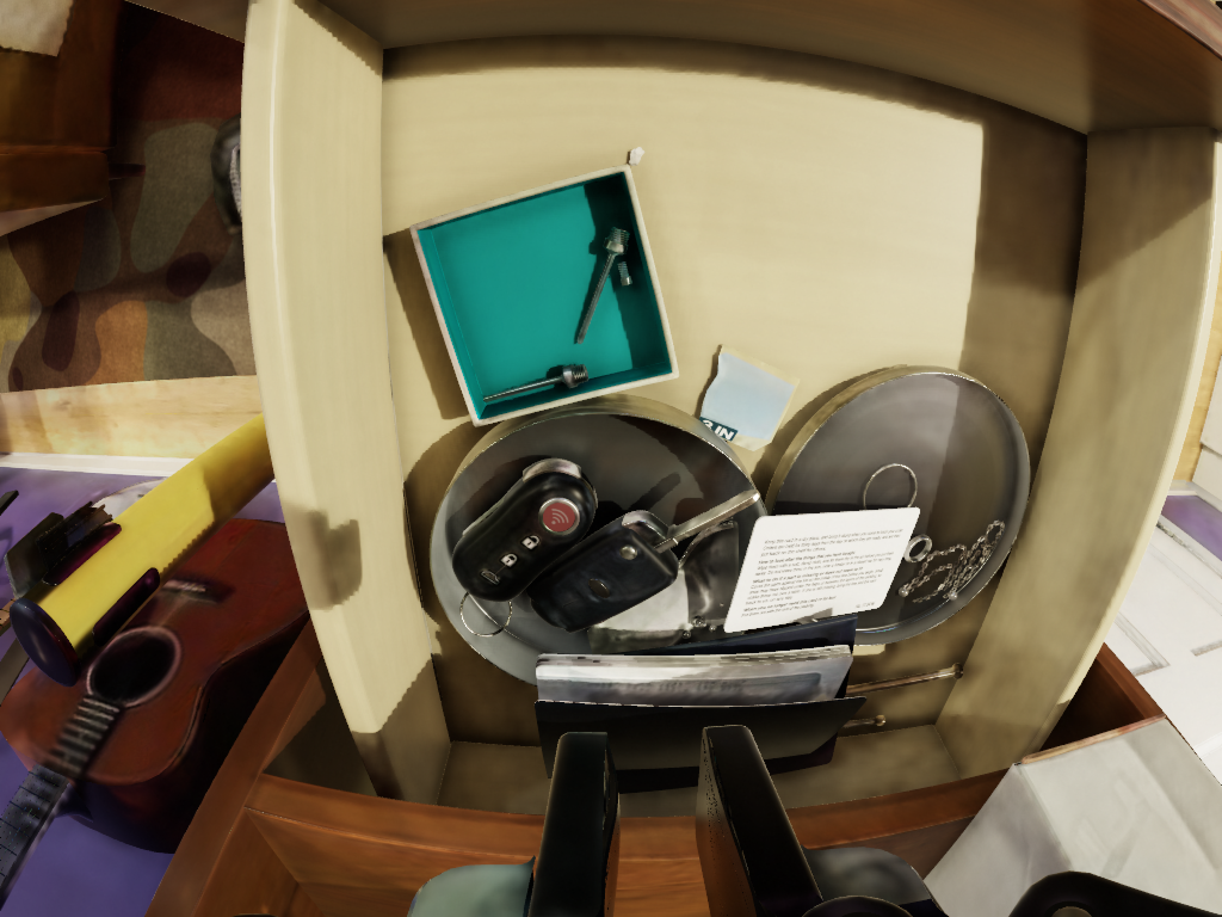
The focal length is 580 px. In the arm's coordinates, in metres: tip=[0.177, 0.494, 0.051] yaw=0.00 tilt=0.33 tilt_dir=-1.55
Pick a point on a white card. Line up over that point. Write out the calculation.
White card: at (790, 548)
Where the gripper would land: (625, 430)
Error right in the picture ≈ 0.061 m
Error up in the picture ≈ -0.038 m
Picture right, in the arm's axes = (cos(yaw), sin(yaw)) = (cos(0.00), sin(0.00)) = (1.000, 0.000)
Picture up, in the arm's axes = (-sin(yaw), cos(yaw)) = (0.000, 1.000)
Move = error right × picture right + error up × picture up = 0.061 × (1.000, 0.000) + (-0.038) × (0.000, 1.000) = (0.061, -0.038) m
Target = tip + move = (0.177, 0.494) + (0.061, -0.038) = (0.238, 0.456) m
Distance to move = √(0.061² + (-0.038)²) = 0.072 m
Already lined up (within 0.02 m)? 0.072 ≥ 0.02, so no
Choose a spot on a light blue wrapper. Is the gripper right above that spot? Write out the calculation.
Light blue wrapper: at (755, 402)
Where the gripper would land: (625, 430)
Error right in the picture ≈ 0.048 m
Error up in the picture ≈ 0.011 m
Picture right, in the arm's axes = (cos(yaw), sin(yaw)) = (cos(0.00), sin(0.00)) = (1.000, 0.000)
Picture up, in the arm's axes = (-sin(yaw), cos(yaw)) = (0.000, 1.000)
Move = error right × picture right + error up × picture up = 0.048 × (1.000, 0.000) + 0.011 × (0.000, 1.000) = (0.048, 0.011) m
Target = tip + move = (0.177, 0.494) + (0.048, 0.011) = (0.225, 0.505) m
Distance to move = √(0.048² + 0.011²) = 0.049 m
Lined up (within 0.02 m)? 0.049 ≥ 0.02, so no
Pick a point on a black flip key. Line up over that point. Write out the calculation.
Black flip key: at (619, 547)
Where the gripper would land: (625, 430)
Error right in the picture ≈ -0.003 m
Error up in the picture ≈ -0.036 m
Picture right, in the arm's axes = (cos(yaw), sin(yaw)) = (cos(0.00), sin(0.00)) = (1.000, 0.000)
Picture up, in the arm's axes = (-sin(yaw), cos(yaw)) = (0.000, 1.000)
Move = error right × picture right + error up × picture up = -0.003 × (1.000, 0.000) + (-0.036) × (0.000, 1.000) = (-0.003, -0.036) m
Target = tip + move = (0.177, 0.494) + (-0.003, -0.036) = (0.174, 0.458) m
Distance to move = √((-0.003)² + (-0.036)²) = 0.036 m
Already lined up (within 0.02 m)? 0.036 ≥ 0.02, so no
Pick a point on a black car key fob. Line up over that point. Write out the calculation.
Black car key fob: at (542, 529)
Where the gripper would land: (625, 430)
Error right in the picture ≈ -0.030 m
Error up in the picture ≈ -0.030 m
Picture right, in the arm's axes = (cos(yaw), sin(yaw)) = (cos(0.00), sin(0.00)) = (1.000, 0.000)
Picture up, in the arm's axes = (-sin(yaw), cos(yaw)) = (0.000, 1.000)
Move = error right × picture right + error up × picture up = -0.030 × (1.000, 0.000) + (-0.030) × (0.000, 1.000) = (-0.030, -0.030) m
Target = tip + move = (0.177, 0.494) + (-0.030, -0.030) = (0.147, 0.464) m
Distance to move = √((-0.030)² + (-0.030)²) = 0.042 m
Already lined up (within 0.02 m)? 0.042 ≥ 0.02, so no
